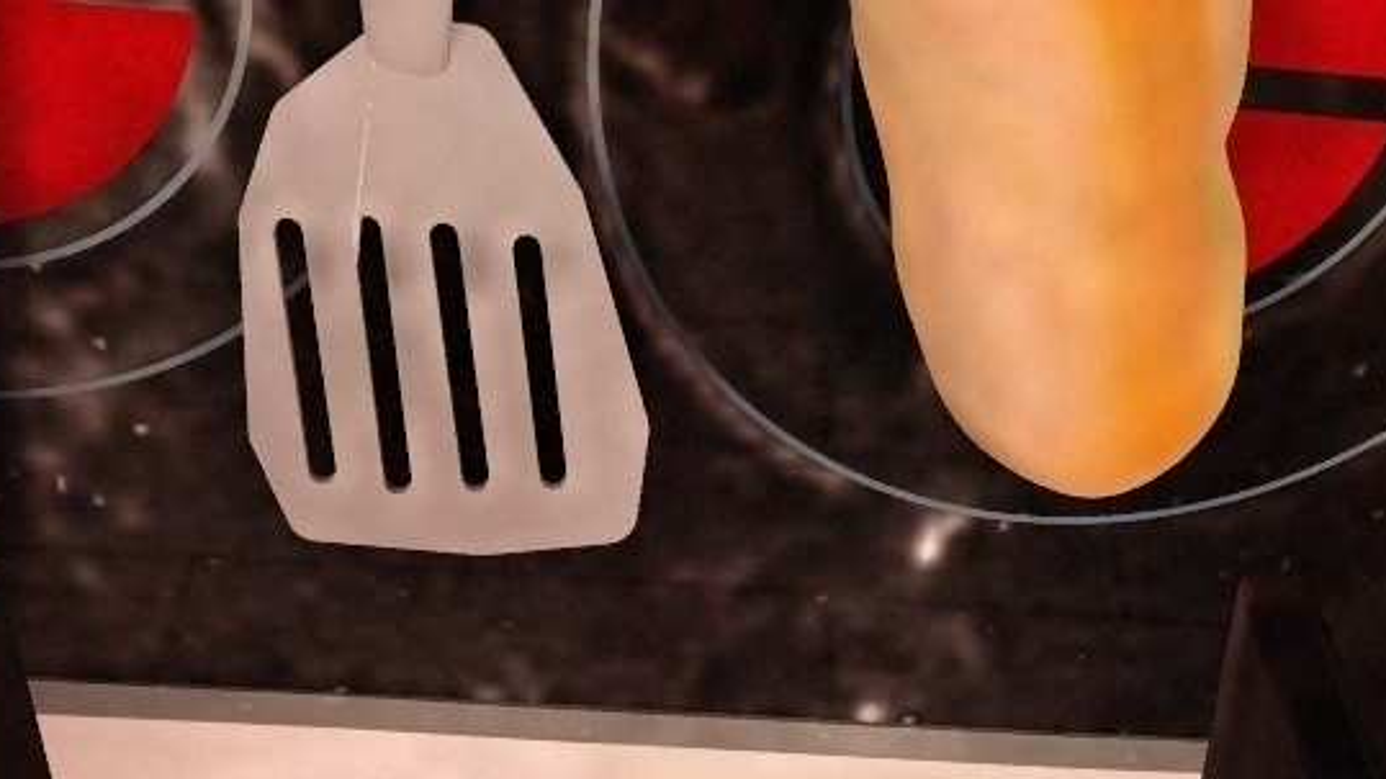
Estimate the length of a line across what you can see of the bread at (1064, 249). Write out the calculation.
Physical span: about 3.1 cm
Edge pixels: (894, 249), (1243, 249)
Span in the image = 1243 - 894 = 349 px
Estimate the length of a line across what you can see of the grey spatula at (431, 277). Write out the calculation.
Physical span: about 3.4 cm
Edge pixels: (242, 286), (603, 269)
Span in the image = sqrt((603 - 242)^2 + (286 - 269)^2) = 361 px
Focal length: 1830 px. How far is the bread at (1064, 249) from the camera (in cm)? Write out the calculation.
Depth = focal length * physical span / span in the image = 1830 * 3.1 / 349 = 16.3 cm
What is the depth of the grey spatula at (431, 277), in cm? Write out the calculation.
Depth = focal length * physical span / span in the image = 1830 * 3.4 / 361 = 17.2 cm
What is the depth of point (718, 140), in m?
0.17
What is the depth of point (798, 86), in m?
0.17
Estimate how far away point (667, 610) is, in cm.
20.9
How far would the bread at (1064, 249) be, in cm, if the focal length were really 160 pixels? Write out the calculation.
Depth = focal length * physical span / span in the image = 160 * 3.1 / 349 = 1.4 cm
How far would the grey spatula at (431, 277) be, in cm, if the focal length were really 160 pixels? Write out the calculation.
Depth = focal length * physical span / span in the image = 160 * 3.4 / 361 = 1.5 cm
